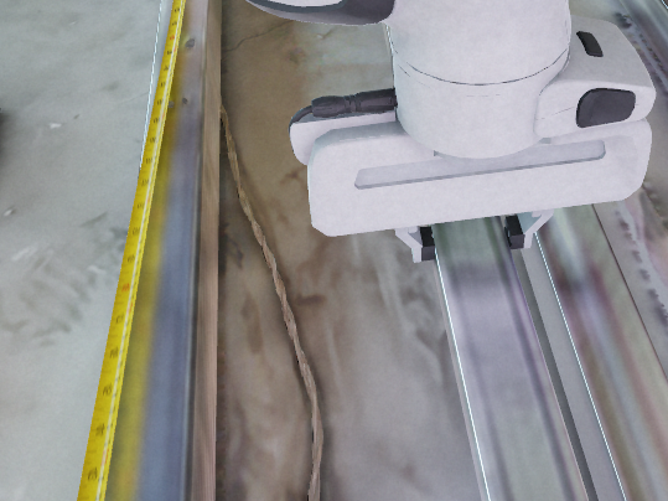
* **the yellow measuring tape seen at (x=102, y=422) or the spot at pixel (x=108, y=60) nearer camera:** the yellow measuring tape seen at (x=102, y=422)
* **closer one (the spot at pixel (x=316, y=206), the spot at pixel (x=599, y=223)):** the spot at pixel (x=316, y=206)
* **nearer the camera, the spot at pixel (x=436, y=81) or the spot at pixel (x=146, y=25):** the spot at pixel (x=436, y=81)
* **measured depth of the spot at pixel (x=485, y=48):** 30 cm
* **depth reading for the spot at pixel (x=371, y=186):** 39 cm
